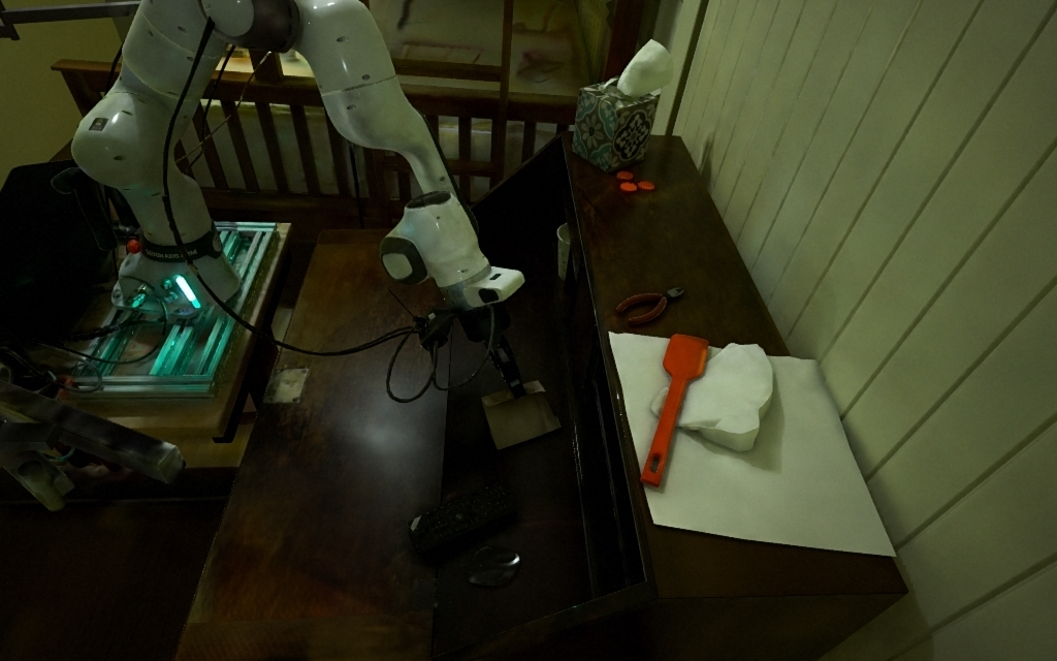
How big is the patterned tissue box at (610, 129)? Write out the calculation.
True size ~ 15.1 cm
Edge pixels: (601, 169), (619, 90)
Apparent size = sqrt((619 - 601)**2 + (169 - 90)**2) = 81 px
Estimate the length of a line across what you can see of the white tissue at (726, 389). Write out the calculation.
True size ~ 9.8 cm
Edge pixels: (695, 378), (768, 405)
Apparent size = sqrt((768 - 695)**2 + (405 - 378)**2) = 78 px
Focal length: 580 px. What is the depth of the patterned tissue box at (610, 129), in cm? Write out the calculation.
Distance from the camera = focal length * true size / apparent size = 580 * 15.1 / 81 = 108.1 cm
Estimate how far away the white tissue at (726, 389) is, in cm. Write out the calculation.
Distance from the camera = focal length * true size / apparent size = 580 * 9.8 / 78 = 72.9 cm
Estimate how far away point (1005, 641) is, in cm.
51.8
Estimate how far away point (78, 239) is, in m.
1.21
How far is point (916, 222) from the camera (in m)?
0.63
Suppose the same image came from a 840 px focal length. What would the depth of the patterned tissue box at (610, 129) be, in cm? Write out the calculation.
Distance from the camera = focal length * true size / apparent size = 840 * 15.1 / 81 = 156.6 cm
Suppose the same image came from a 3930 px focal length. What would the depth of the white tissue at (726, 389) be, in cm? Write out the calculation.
Distance from the camera = focal length * true size / apparent size = 3930 * 9.8 / 78 = 493.8 cm
